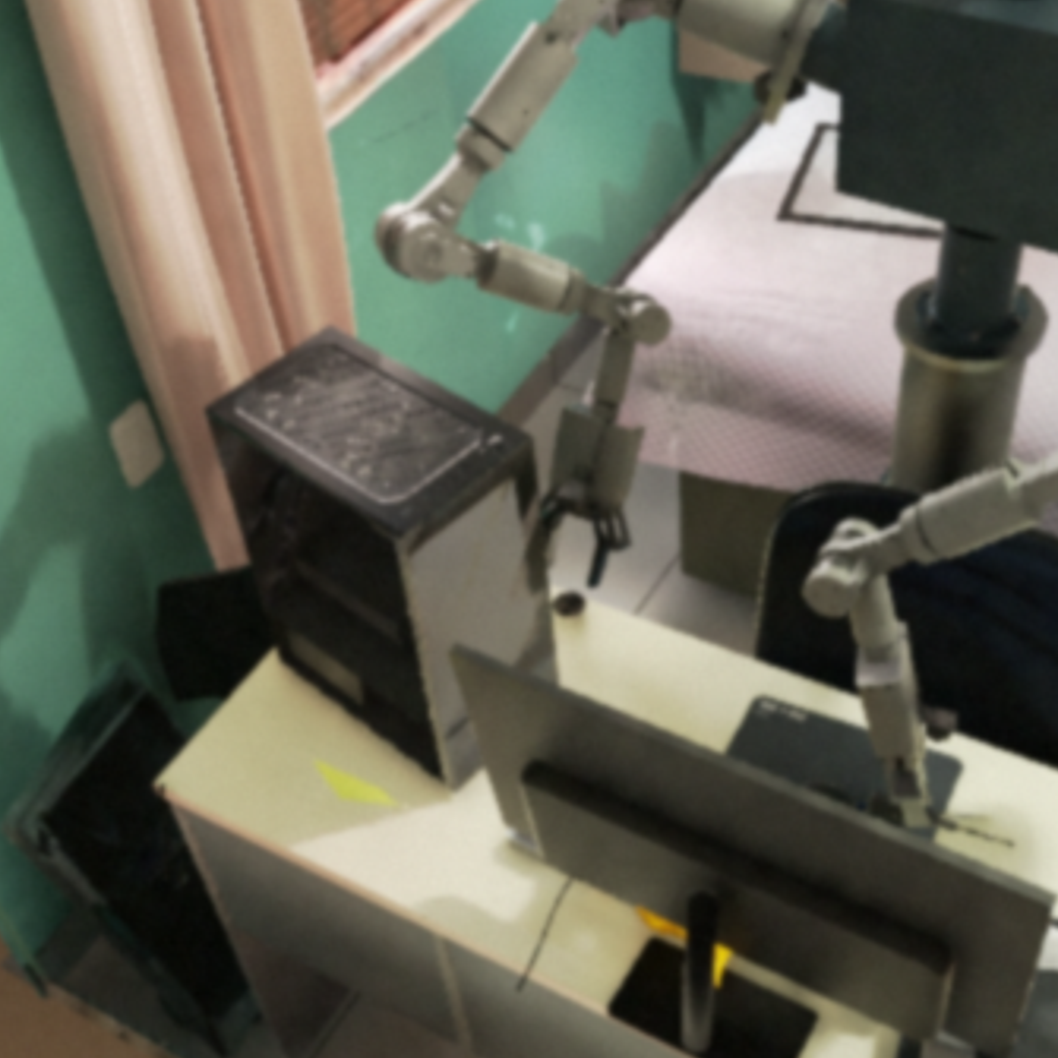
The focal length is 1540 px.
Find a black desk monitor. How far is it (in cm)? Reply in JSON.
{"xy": [759, 860], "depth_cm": 132.7}
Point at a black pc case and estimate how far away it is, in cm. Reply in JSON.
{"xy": [450, 510], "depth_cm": 147.8}
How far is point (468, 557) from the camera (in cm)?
153.9
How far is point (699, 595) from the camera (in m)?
2.935
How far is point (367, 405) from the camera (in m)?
1.581
